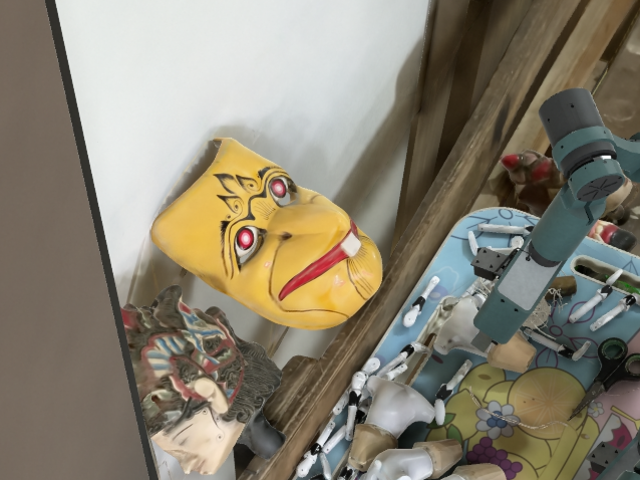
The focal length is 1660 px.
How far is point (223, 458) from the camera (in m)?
1.65
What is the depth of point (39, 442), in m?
1.11
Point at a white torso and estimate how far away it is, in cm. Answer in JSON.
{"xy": [386, 420], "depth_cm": 174.7}
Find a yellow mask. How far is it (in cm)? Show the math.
Location: (303, 236)
Edges: (188, 188), (362, 305)
Size in the image = √((362 - 188)² + (305 - 188)²) = 210 px
Actual size ≈ 22.5 cm
Depth = focal length × actual size / size in the image = 1660 × 22.5 / 210 = 177.9 cm
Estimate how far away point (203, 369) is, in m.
1.65
